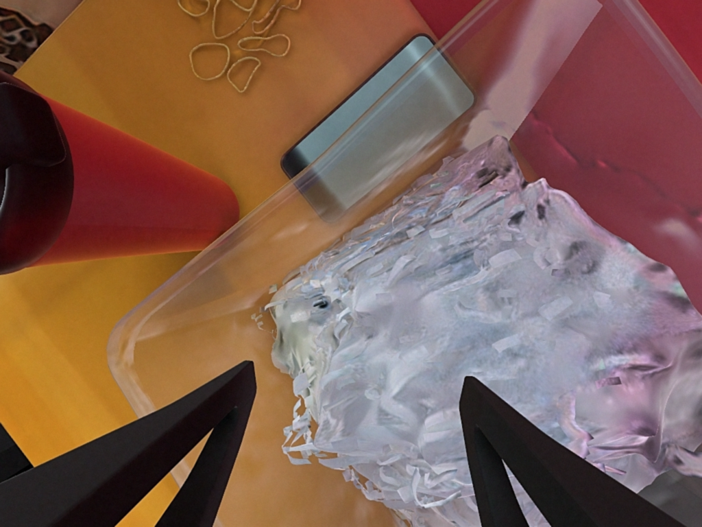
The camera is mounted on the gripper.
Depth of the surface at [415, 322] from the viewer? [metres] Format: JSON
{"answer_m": 0.167}
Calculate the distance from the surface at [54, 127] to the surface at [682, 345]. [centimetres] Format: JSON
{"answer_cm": 30.2}
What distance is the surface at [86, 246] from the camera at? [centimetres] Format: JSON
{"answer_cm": 14.8}
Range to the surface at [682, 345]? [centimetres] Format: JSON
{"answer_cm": 16.3}
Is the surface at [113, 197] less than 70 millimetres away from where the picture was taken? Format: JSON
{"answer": false}
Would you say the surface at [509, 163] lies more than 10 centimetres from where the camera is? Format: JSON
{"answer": true}
